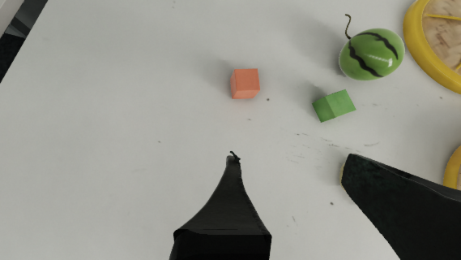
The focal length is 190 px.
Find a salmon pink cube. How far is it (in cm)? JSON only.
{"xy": [241, 79], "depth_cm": 28.1}
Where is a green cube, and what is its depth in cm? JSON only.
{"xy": [322, 106], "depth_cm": 29.2}
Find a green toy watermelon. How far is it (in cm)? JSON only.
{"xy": [360, 59], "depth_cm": 27.6}
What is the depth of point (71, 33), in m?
0.327
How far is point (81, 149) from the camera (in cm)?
28.3
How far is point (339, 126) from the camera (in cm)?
30.7
